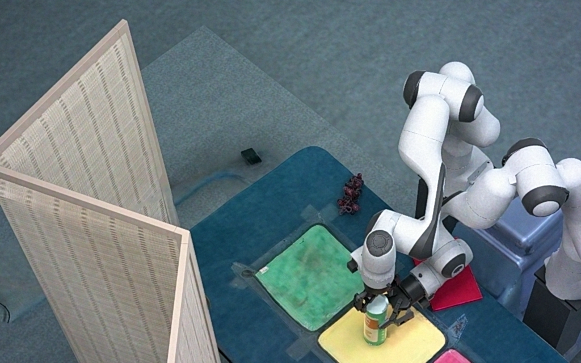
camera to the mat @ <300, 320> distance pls Approximately 3.23 m
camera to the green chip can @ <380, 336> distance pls Approximately 3.13 m
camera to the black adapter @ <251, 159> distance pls Approximately 4.44 m
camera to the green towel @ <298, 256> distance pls Approximately 3.36 m
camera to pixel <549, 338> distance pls Approximately 3.44 m
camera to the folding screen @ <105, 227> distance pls Approximately 2.39 m
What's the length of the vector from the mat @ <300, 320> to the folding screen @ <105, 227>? Approximately 1.00 m
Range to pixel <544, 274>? Approximately 3.28 m
